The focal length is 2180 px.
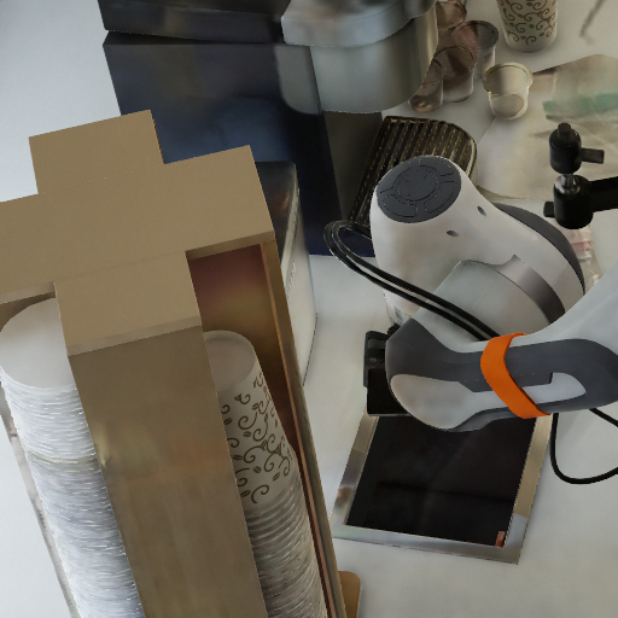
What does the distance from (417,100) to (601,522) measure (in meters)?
0.607

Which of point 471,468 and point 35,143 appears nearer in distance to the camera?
point 35,143

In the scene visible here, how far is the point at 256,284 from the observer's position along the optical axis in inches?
63.33

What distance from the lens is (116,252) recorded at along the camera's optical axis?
1.517 m

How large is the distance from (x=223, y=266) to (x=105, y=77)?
99.9cm

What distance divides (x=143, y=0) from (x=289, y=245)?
28.6 cm

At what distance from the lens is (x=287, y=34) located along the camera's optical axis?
2.081 m

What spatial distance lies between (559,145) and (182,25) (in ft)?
1.522

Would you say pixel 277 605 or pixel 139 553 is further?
pixel 277 605

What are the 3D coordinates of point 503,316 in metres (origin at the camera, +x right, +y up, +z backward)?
(0.150, -0.006, -1.677)

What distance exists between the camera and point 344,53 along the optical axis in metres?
2.087

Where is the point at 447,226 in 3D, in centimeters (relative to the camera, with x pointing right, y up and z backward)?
(10.7, 6.4, -169.3)

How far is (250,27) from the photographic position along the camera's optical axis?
2.091 metres

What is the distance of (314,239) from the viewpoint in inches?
89.98

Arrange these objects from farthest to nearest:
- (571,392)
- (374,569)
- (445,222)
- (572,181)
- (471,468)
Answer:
(471,468), (374,569), (572,181), (445,222), (571,392)

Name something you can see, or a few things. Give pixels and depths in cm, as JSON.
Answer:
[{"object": "white coffee pod", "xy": [509, 87], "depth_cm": 237.2}]

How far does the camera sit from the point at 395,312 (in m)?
1.813

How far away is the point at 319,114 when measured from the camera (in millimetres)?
2153
